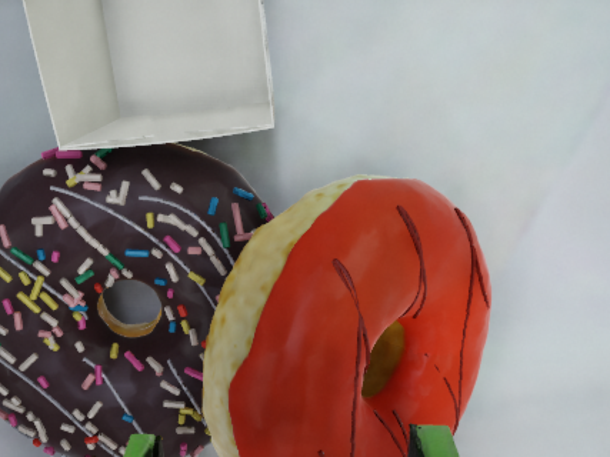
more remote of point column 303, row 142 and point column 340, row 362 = Point column 303, row 142
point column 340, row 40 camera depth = 220 mm
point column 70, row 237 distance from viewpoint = 186 mm
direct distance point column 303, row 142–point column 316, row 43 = 30 mm
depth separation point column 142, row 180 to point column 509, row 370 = 64 mm
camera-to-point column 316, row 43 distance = 219 mm
